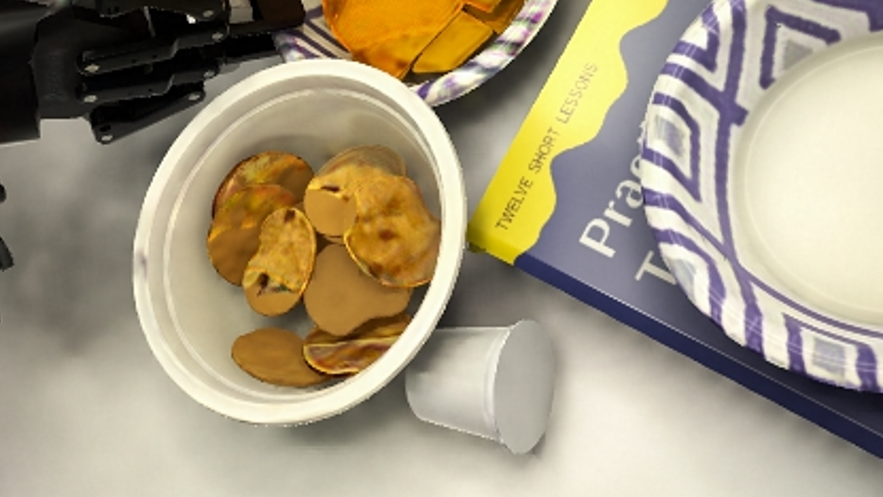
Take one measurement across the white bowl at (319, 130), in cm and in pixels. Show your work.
Actual size: about 15.4 cm
Edges: (214, 411), (384, 72)
Size in pixels = sqrt((384 - 214)^2 + (411 - 72)^2) = 379 px
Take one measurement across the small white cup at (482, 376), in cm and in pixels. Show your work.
Actual size: about 4.2 cm
Edges: (463, 431), (500, 327)
Size in pixels = sqrt((500 - 463)^2 + (431 - 327)^2) = 110 px
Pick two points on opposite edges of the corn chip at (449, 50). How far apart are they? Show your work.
Actual size: about 3.3 cm
Edges: (430, 72), (479, 19)
Size in pixels = sqrt((479 - 430)^2 + (72 - 19)^2) = 72 px
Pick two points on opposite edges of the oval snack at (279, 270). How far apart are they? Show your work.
Actual size: about 4.9 cm
Edges: (263, 314), (301, 212)
Size in pixels = sqrt((301 - 263)^2 + (314 - 212)^2) = 109 px
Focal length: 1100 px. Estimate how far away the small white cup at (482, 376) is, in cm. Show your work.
Distance = focal length * actual size / size in pixels = 1100 * 4.2 / 110 = 42.0 cm
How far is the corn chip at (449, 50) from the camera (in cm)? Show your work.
Distance = focal length * actual size / size in pixels = 1100 * 3.3 / 72 = 50.4 cm
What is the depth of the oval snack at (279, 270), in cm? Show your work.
Distance = focal length * actual size / size in pixels = 1100 * 4.9 / 109 = 49.4 cm
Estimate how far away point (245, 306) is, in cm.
51.2
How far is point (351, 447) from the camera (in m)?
0.48
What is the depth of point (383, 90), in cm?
45.4
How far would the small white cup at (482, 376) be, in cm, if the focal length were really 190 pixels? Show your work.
Distance = focal length * actual size / size in pixels = 190 * 4.2 / 110 = 7.3 cm
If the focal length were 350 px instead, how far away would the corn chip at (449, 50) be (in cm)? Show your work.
Distance = focal length * actual size / size in pixels = 350 * 3.3 / 72 = 16.0 cm
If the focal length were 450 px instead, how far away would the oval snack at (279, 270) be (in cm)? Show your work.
Distance = focal length * actual size / size in pixels = 450 * 4.9 / 109 = 20.2 cm
